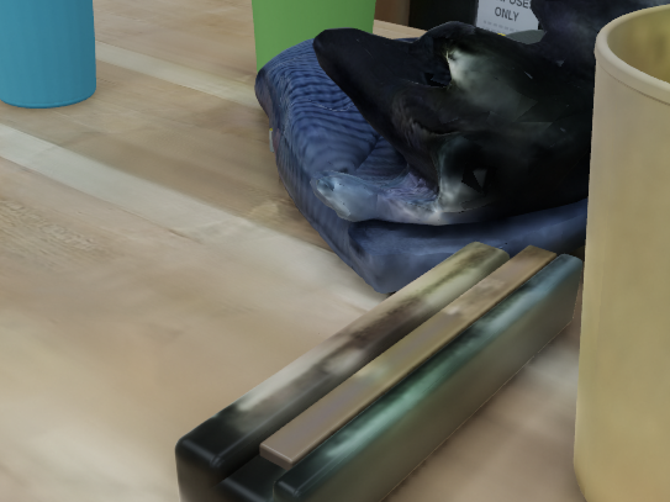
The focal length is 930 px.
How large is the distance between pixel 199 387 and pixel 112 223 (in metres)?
0.125

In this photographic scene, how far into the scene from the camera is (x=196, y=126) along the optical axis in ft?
1.610

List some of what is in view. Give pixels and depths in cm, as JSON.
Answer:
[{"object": "stapler", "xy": [249, 464], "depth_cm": 22.0}]

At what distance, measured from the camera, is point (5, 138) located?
0.470 meters

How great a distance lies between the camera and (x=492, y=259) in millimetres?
310

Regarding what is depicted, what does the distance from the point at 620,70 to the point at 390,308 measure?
11.4 centimetres

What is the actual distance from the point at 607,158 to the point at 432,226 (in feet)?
0.490

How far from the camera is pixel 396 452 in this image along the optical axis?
0.237 meters

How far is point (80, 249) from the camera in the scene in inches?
14.40

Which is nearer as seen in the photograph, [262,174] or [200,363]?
[200,363]

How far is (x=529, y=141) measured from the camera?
0.324 m

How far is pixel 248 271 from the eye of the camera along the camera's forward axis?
352 mm

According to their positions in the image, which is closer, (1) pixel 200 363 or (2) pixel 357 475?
(2) pixel 357 475

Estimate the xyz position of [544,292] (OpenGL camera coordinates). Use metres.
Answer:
(0.066, -0.013, -0.292)

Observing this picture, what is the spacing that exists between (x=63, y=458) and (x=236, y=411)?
0.059 metres

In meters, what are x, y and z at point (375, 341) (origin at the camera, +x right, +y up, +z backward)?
(0.012, -0.026, -0.262)

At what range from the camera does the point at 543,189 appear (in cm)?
33.6
